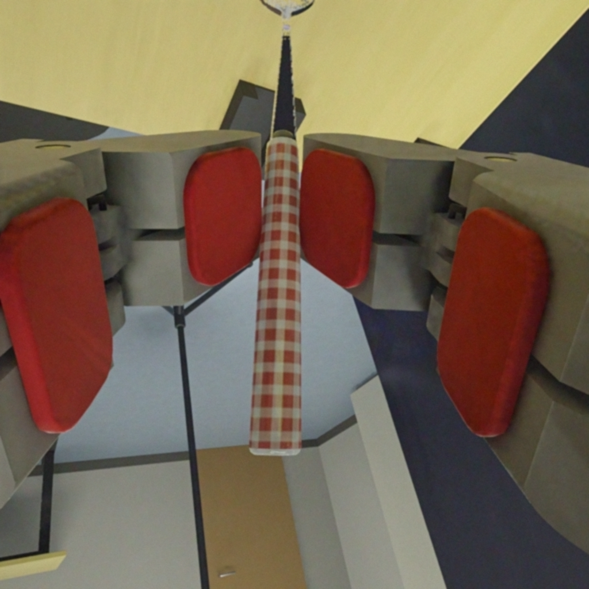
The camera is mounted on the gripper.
Q: distance from camera to the surface at <510, 436>?
A: About 0.06 m.
Q: From this vantage point, how far off is the surface at <453, 537>?
A: About 1.32 m.
Q: 0.2 m — is the surface at <371, 193> closer than that to the camera?
A: Yes.
Q: How far into the scene is the surface at <490, 128>, counting from the camera?
A: About 1.21 m.
Q: Give the 3D distance separating the surface at <461, 546> and the surface at <371, 193>.
A: About 1.47 m.
Q: Depth to the surface at <461, 546>, please.
A: About 1.29 m.
